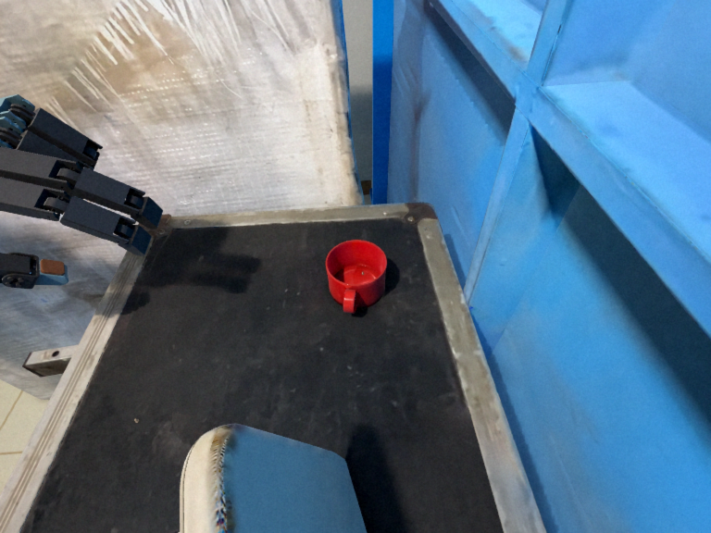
Which has the larger distance to the camera, the spot at x=561, y=186 or the spot at x=280, y=349? the spot at x=280, y=349
How far away does the red cup at pixel x=357, y=285 sit from the point where this was shot in millimeters? Write numbers in words. three hundred ninety-four millimetres
Camera distance of the spot at x=398, y=379 in millimeters? Write numbers in words. three hundred seventy-one millimetres
Which is nearer to the camera, would you say: the spot at x=291, y=408 or the spot at x=117, y=15? the spot at x=291, y=408
